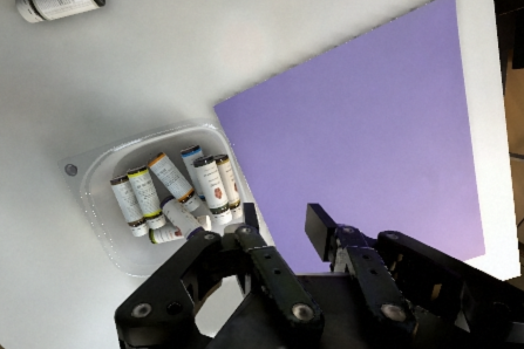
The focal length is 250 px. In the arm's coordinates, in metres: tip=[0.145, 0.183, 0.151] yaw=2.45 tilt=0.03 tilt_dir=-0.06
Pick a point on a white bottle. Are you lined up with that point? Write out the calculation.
White bottle: at (141, 186)
Where the gripper would land: (261, 164)
Gap right in the picture ≈ -0.141 m
Gap up in the picture ≈ -0.022 m
Picture right, in the arm's axes = (cos(yaw), sin(yaw)) = (cos(2.45), sin(2.45)) = (-0.770, 0.638)
Picture up, in the arm's axes = (-sin(yaw), cos(yaw)) = (-0.638, -0.770)
Move = gap right × picture right + gap up × picture up = -0.141 × (-0.770, 0.638) + (-0.022) × (-0.638, -0.770) = (0.123, -0.073) m
Goal = tip + move = (0.145, 0.183) + (0.123, -0.073) = (0.268, 0.110) m
Length of the move = √(0.123² + (-0.073)²) = 0.143 m
Lined up (within 0.02 m)? 0.143 ≥ 0.02, so no
